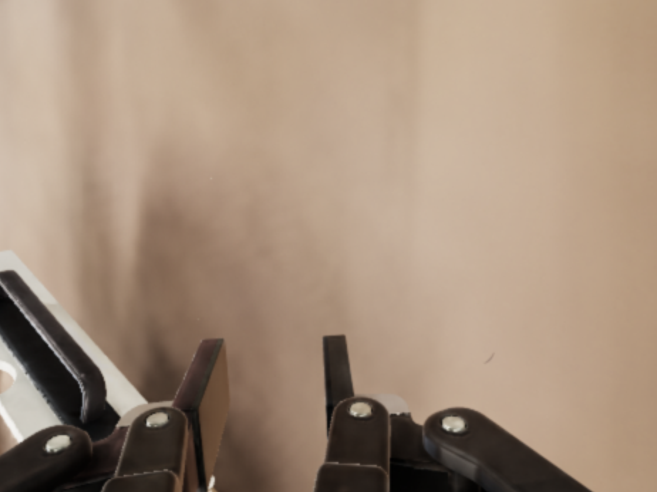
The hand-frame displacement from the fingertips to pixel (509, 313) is 133 millimeters to the right, 54 millimeters down and 168 millimeters forward.
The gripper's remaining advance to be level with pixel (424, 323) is 203 millimeters.
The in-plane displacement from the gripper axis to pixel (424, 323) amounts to 88 millimeters to the right and 77 millimeters down.
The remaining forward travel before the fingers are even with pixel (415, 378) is 206 millimeters.
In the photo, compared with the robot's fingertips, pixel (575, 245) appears higher.
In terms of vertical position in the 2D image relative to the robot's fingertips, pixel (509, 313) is further up.
